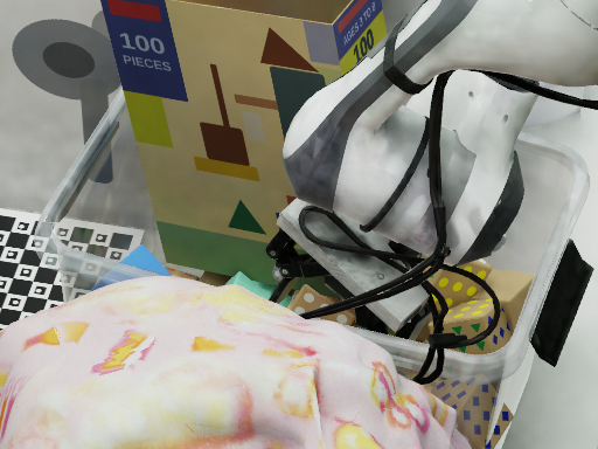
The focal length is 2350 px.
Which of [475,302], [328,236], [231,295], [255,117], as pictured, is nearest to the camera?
[231,295]

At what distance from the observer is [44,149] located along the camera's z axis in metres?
2.337

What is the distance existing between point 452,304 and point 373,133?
447mm

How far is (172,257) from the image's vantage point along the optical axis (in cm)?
217.6

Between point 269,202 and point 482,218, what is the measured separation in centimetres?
34.7

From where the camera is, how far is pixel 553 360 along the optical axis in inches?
78.78

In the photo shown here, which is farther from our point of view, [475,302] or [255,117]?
[475,302]

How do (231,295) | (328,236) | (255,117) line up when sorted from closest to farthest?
(231,295) < (328,236) < (255,117)

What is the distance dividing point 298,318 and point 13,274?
67.5 centimetres

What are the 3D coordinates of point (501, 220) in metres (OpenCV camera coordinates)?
(0.153, -0.003, 1.777)

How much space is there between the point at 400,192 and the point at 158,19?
0.346m

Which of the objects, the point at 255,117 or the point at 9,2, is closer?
the point at 255,117

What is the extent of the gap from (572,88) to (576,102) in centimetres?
83.2

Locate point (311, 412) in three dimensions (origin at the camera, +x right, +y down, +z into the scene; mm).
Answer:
(8, 128, 1605)

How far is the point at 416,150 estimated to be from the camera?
5.765 feet

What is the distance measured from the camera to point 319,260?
1.878 metres

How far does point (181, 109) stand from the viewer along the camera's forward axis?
2050 millimetres

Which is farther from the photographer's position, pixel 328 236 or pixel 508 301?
pixel 508 301

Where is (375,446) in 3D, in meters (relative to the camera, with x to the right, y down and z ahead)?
(0.053, 0.152, 1.620)

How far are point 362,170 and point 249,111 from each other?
28.3 cm

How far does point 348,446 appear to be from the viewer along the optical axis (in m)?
1.611

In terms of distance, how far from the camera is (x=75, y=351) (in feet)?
5.567

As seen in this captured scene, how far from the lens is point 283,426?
1.615m
